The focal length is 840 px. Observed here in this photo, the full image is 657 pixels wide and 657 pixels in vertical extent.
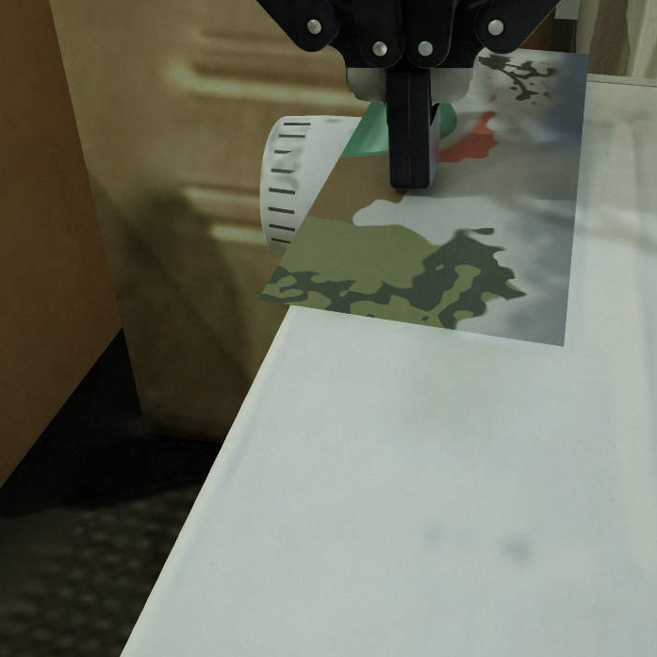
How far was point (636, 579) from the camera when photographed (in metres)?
0.149

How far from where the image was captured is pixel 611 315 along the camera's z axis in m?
0.210

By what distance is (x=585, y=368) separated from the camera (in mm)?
194

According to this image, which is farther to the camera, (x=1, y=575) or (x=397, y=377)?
(x=1, y=575)

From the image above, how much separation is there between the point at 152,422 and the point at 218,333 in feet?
0.618

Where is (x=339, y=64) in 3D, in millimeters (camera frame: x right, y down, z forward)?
(10, -221, 704)

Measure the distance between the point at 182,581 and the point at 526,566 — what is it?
2.44 inches

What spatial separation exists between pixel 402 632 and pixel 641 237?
0.482 ft

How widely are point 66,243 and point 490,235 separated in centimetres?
84.6

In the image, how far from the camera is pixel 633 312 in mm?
211

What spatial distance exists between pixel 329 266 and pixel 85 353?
91.2cm

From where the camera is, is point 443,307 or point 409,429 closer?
point 409,429

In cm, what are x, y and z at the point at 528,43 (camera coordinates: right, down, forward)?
(18.6, -26.5, 78.0)

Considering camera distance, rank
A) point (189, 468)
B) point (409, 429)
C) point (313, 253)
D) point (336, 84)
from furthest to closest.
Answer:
point (189, 468), point (336, 84), point (313, 253), point (409, 429)

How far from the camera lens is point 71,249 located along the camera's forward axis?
3.323 feet

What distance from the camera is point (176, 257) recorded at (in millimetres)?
872

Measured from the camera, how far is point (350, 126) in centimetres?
33.0

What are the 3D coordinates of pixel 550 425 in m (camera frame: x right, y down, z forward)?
(0.048, 0.021, 0.180)

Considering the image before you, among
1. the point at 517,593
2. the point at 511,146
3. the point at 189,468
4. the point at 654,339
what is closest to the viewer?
the point at 517,593

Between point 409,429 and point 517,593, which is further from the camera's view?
point 409,429

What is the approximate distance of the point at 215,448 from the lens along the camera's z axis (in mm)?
1034

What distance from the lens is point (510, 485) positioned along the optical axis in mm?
166

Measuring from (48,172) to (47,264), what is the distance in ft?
0.344
